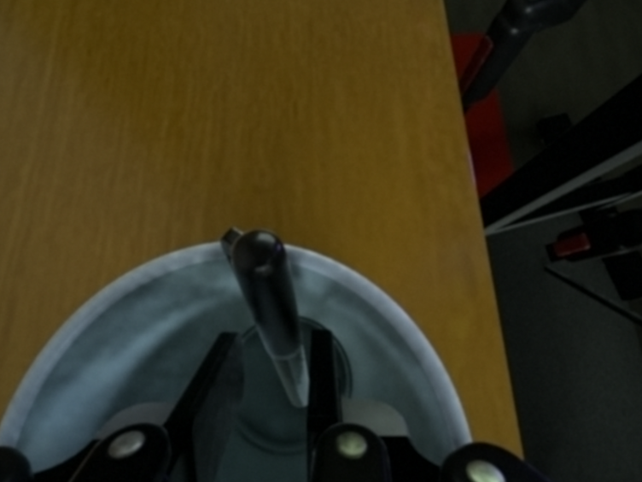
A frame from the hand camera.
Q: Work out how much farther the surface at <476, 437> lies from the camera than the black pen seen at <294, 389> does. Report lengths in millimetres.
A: ~43 mm.
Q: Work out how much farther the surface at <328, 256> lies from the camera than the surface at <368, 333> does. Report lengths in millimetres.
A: ~103 mm.
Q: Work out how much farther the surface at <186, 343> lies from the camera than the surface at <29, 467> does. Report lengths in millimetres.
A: ~71 mm.
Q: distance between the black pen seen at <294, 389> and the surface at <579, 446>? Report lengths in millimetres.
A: ~1064 mm.
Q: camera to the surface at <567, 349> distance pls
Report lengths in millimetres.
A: ~877 mm.
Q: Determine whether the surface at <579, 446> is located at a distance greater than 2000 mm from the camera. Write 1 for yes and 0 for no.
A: 0
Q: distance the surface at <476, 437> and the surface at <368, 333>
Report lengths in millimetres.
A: ~131 mm.
